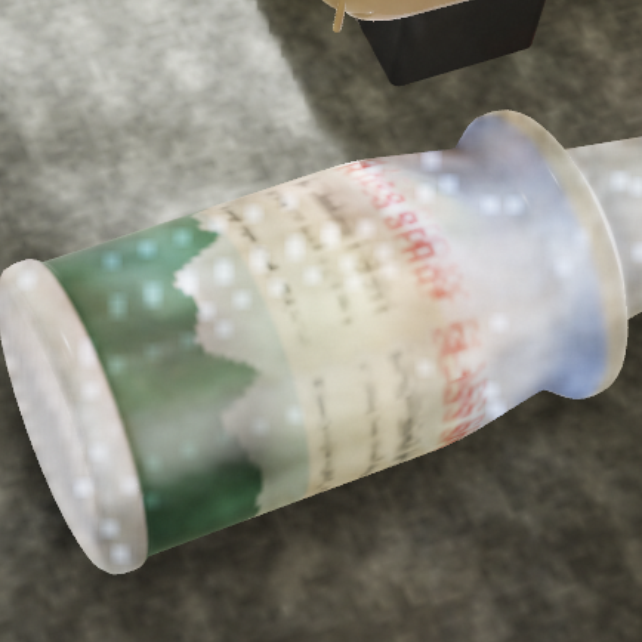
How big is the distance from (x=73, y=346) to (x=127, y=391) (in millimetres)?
18

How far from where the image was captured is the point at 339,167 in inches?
25.99

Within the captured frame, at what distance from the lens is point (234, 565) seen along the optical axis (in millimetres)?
669

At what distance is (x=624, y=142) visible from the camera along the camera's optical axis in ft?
2.25

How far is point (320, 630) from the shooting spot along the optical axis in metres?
0.66

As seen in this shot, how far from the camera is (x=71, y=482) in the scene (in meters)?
0.64

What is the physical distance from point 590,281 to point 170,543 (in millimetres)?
131

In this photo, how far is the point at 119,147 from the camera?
28.97 inches

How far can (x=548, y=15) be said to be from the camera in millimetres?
777

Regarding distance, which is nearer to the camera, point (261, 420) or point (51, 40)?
point (261, 420)

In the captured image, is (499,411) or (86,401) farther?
(499,411)

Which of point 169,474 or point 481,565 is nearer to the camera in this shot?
point 169,474

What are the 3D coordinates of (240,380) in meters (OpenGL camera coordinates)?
(-0.020, -0.015, -0.614)

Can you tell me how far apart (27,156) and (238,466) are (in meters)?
0.16

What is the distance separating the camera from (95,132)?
0.74 meters

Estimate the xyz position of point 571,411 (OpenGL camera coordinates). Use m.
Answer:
(0.073, -0.026, -0.704)

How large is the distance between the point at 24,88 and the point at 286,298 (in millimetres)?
161

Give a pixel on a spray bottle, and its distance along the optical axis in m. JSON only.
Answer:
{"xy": [139, 348], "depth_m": 0.609}
